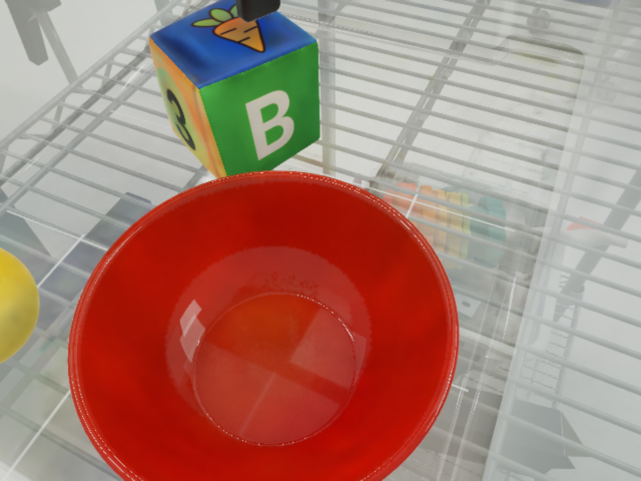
1. What's the as-the-crow-flies distance from the point at column 298, row 361 to the point at column 219, row 12 (inches)? Roughly is fine. Write numbers in words.
eight inches
2. Compute the depth of the red bowl at column 228, row 321 in camera coordinates. In inches, please. Roughly is fine. Write numbers in words.
eleven inches
3. Work out how far the colourful toy cube at column 269, row 75 is from the camera's viewpoint. In inches, please. Roughly is fine. Write numbers in words.
twelve inches
4. What's the camera depth reading for the point at column 181, row 205 (inches)? Roughly is fine. Write numbers in words.
ten inches
